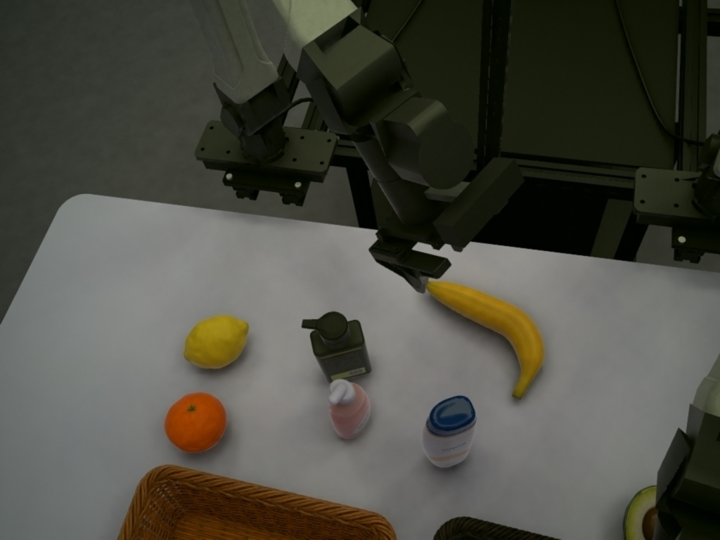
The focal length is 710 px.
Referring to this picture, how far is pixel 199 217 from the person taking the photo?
104.9 cm

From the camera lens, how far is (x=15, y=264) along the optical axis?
1963 mm

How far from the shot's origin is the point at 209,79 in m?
2.229

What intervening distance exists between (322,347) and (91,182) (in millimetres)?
1507

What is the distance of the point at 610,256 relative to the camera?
149.4 cm

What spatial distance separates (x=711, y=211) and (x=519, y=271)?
24.3 cm

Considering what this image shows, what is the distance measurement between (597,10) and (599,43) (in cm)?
7.4

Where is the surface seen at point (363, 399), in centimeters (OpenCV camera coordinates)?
(0.4, 14.8, 81.1)

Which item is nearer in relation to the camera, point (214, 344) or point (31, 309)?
point (214, 344)

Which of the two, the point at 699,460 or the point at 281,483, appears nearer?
the point at 699,460

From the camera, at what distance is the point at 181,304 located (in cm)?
98.0

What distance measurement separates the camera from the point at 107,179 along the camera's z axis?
6.807 feet

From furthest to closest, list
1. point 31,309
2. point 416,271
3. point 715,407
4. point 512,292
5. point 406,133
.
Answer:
point 31,309 > point 512,292 > point 416,271 > point 406,133 > point 715,407

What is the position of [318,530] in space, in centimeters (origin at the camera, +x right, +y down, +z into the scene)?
(-4.6, 28.7, 77.8)

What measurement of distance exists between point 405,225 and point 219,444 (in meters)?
0.383

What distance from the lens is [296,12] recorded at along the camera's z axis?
0.594 m

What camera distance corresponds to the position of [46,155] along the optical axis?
2.151 m
